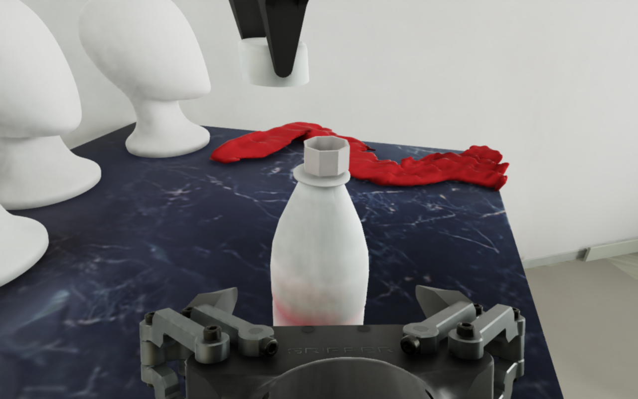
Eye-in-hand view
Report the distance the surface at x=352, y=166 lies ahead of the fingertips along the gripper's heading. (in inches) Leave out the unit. 16.5
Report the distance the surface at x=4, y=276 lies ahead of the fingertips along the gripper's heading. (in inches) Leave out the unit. 6.8
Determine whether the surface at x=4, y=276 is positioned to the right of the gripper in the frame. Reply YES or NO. NO
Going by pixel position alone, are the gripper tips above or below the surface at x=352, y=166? below
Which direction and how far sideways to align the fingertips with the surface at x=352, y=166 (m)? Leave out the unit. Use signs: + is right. 0.060
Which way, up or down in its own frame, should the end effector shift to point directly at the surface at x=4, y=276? down
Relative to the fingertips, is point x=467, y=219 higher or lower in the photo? higher
